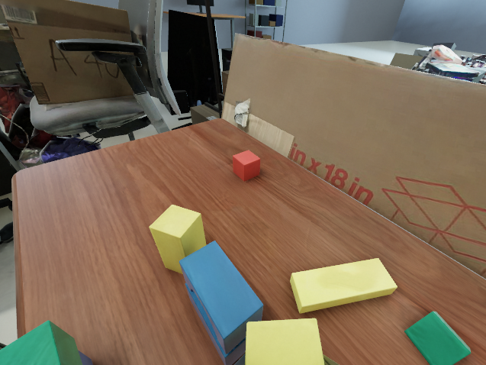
Which do the jaws come closer to, the yellow flat block located at column 313, row 292 or the blue arch block located at column 208, row 285? Reply in plain English. The blue arch block — that one's closer.
